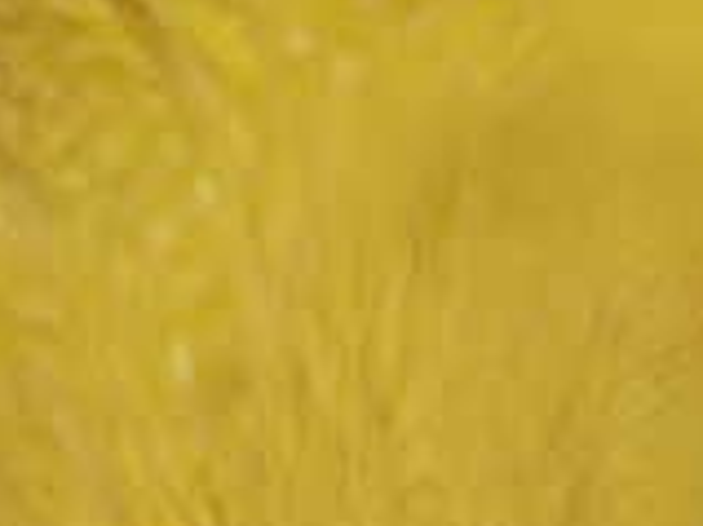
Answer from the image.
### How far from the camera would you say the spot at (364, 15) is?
10.4 cm from the camera.

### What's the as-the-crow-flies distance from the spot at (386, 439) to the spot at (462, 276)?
Straight line: 0.7 cm.

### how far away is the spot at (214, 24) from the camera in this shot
About 10.4 cm.

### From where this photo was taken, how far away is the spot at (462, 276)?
The camera is 9.8 cm from the spot at (462, 276).

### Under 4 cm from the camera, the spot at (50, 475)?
No.

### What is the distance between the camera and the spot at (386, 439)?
I'd say 9.4 cm.

